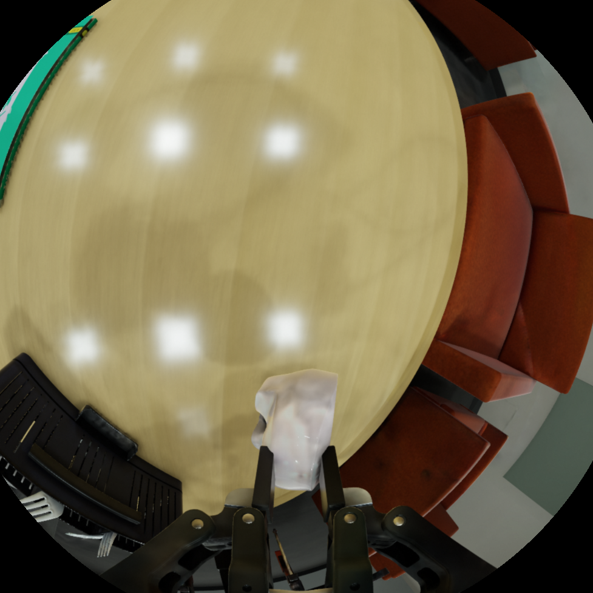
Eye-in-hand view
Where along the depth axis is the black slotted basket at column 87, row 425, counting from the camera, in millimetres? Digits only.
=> 154
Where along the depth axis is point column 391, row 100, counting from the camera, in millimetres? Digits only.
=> 194
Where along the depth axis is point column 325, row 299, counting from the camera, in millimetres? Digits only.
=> 223
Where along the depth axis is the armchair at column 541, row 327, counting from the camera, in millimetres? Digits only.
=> 563
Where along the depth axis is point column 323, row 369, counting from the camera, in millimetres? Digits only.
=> 243
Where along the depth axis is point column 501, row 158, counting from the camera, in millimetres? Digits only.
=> 449
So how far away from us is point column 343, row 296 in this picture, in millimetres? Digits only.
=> 229
